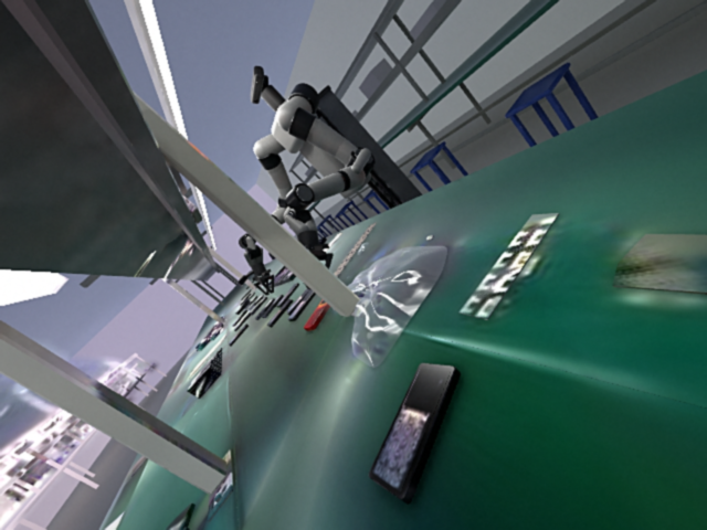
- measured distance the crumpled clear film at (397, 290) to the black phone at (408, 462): 27.3 cm.
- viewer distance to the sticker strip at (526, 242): 37.7 cm.
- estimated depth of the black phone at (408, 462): 26.6 cm.
